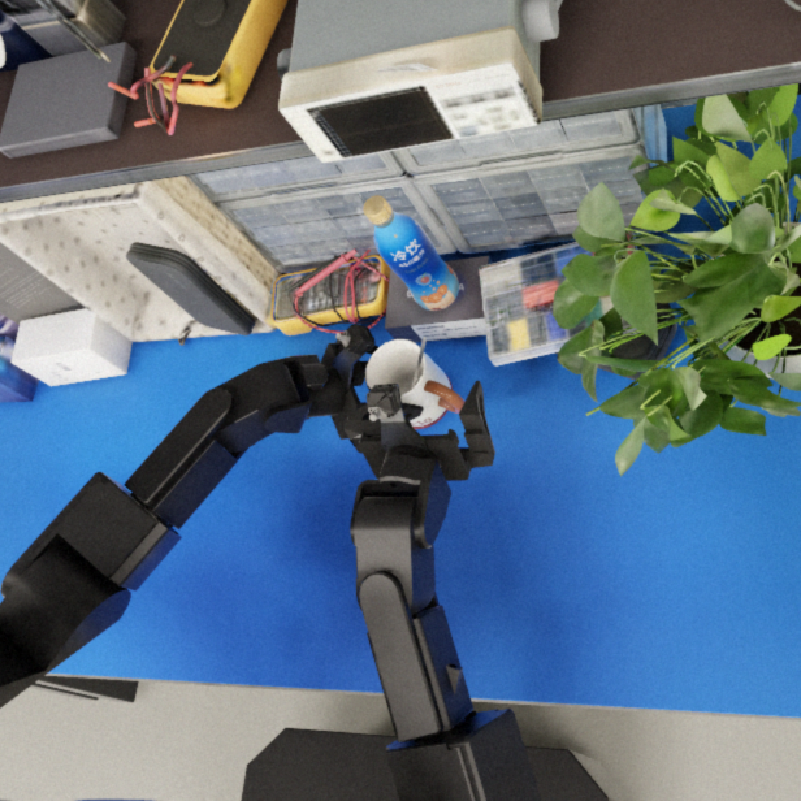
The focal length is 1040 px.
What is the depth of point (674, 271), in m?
1.126
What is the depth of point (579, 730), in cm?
180.6
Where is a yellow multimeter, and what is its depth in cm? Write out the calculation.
Position in the image: (356, 298)
Endpoints: (270, 316), (380, 276)
Size in the image = sqrt((380 - 270)^2 + (316 - 276)^2) = 117 px
True size ≈ 16.8 cm
Distance = focal length * true size / size in the image = 1040 * 16.8 / 117 = 149.3 cm
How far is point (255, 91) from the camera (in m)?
1.038
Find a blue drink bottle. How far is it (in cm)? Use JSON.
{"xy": [407, 241], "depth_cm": 120.1}
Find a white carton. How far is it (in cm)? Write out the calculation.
Position in the image: (72, 347)
Endpoints: (11, 356), (127, 338)
Size in the image = sqrt((127 - 11)^2 + (356 - 338)^2) = 117 px
True size ≈ 16.3 cm
Distance = focal length * true size / size in the image = 1040 * 16.3 / 117 = 144.9 cm
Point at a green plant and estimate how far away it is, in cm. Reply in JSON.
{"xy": [778, 291], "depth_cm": 97.6}
